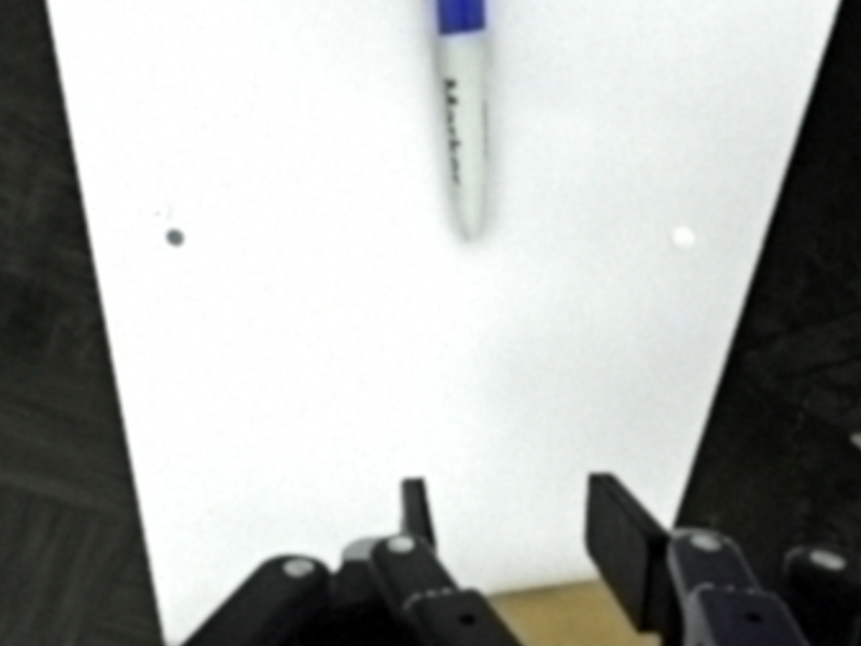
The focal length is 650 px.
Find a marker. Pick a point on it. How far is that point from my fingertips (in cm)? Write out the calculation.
Where the fingertips would meet: pixel (504, 508), depth ≈ 16.7 cm
Marker: pixel (467, 101), depth ≈ 24.3 cm
Ahead = object depth − fingertip depth = 24.3 − 16.7 = 7.6 cm
Right of the fingertips ≈ 0.1 cm
Down from the fingertips ≈ -13.5 cm
Straight-line distance = √(ahead² + right² + down²) = √(7.6² + 0.1² + (-13.5)²) = 15.5 cm
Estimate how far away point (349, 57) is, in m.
0.247
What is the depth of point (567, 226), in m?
0.287
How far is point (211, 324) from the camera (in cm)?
29.2
